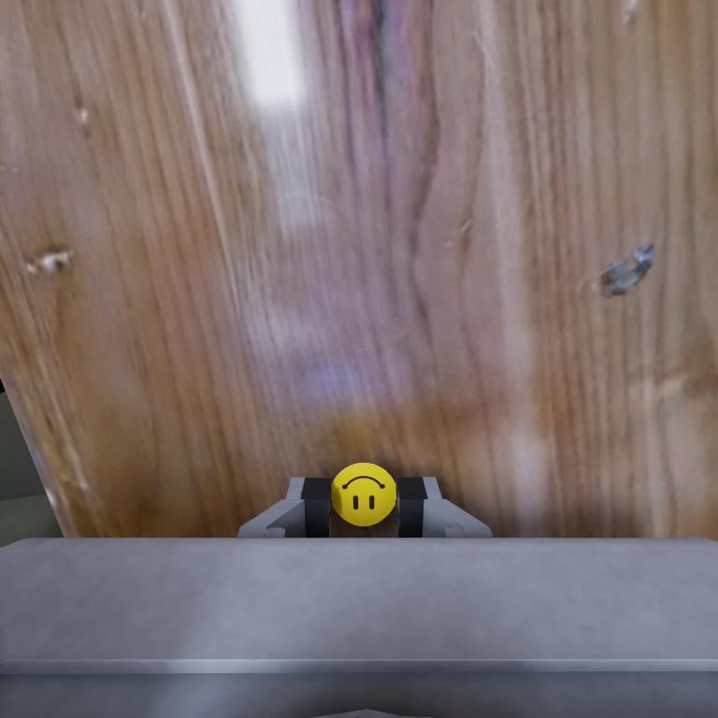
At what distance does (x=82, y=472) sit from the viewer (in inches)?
8.40

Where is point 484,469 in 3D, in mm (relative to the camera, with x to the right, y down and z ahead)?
(57, 50, 211)

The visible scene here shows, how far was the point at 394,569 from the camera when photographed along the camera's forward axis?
4.40 inches

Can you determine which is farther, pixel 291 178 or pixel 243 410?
pixel 243 410

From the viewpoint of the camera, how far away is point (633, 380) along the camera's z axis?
0.198 metres

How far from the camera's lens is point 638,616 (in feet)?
0.324

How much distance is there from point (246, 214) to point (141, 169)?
0.042 m

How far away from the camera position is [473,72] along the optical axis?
0.547 feet

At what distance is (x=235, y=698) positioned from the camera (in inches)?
3.32

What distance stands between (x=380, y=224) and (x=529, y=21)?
8.4 cm

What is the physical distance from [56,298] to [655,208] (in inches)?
9.40

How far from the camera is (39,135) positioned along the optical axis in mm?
174

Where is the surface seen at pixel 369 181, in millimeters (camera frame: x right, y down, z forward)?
(4, -67, 177)

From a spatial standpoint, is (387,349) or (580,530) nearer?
(387,349)

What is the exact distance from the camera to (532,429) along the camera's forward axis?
0.205m

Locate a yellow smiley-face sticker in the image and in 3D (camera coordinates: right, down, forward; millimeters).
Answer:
[377,491], at (7, 49, 174)

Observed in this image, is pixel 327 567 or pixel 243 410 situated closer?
pixel 327 567

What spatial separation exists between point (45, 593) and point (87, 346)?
0.117 meters
